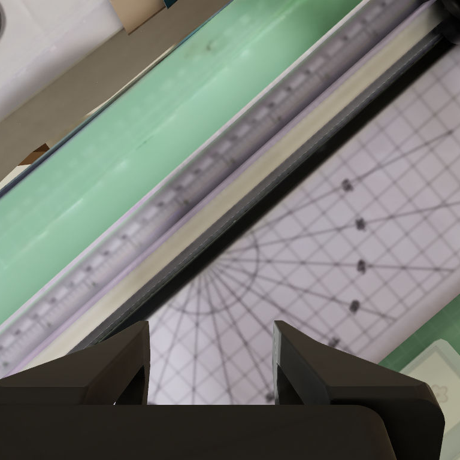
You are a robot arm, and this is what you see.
[request] Forward gap along the tool axis between gripper tips and point (249, 39)?
[reply] 17.9 centimeters.
[request] What lateral offset separates point (249, 39) from the gripper's fingertips?
[reply] 1.8 centimeters right.
[request] Does the end effector need a leftward or rightward shift to align with point (436, 197)?
[reply] Right.
[request] In the gripper frame, how far must I translate up or down so I'm aligned with point (436, 197)?
[reply] 0.8 centimeters up.
[request] Determine, in the wrist camera frame, whether the TCP must shift up or down to point straight at point (249, 39).
[reply] Up.
[request] Along the direction of approach, how far does point (436, 197) lie ahead of the tips?
[reply] 9.8 centimeters.
